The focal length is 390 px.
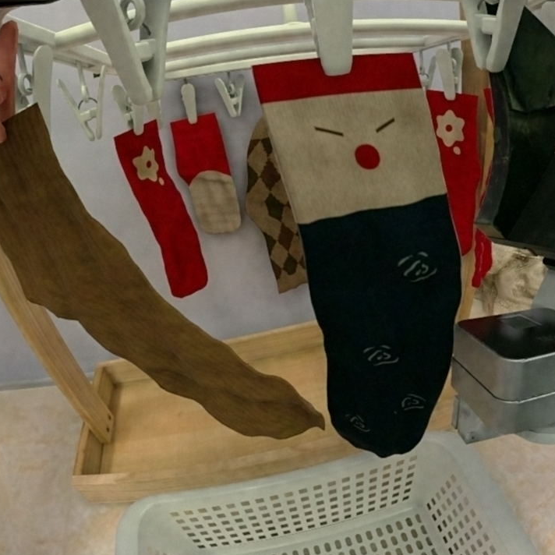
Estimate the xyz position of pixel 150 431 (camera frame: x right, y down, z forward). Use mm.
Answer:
(-182, 225, 522)

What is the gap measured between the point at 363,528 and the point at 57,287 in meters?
0.389

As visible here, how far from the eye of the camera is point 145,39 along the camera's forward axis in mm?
123

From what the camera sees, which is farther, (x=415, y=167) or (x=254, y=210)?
(x=254, y=210)

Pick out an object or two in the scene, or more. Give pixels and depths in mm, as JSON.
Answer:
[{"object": "brown sock", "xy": [70, 283], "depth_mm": 180}, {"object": "red sock", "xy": [151, 191], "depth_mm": 385}, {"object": "white plastic basket", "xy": [510, 541], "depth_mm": 238}, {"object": "navy sock", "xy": [351, 196], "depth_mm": 142}]

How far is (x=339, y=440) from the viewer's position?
1.396 ft

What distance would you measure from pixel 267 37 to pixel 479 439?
11.29 inches

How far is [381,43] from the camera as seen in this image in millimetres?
338

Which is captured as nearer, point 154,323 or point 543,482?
point 154,323

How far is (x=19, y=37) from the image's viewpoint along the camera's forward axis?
0.142 m

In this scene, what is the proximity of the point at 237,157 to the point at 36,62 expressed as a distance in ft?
1.228

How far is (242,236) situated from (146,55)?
1.519 feet

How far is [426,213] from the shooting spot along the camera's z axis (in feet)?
0.495

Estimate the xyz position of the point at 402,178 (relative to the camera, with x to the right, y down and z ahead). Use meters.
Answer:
(0.048, -0.037, 0.141)

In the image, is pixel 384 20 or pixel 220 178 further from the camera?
pixel 220 178

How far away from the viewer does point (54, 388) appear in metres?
0.617

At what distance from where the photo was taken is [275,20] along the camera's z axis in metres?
0.429

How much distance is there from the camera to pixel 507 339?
0.100 m
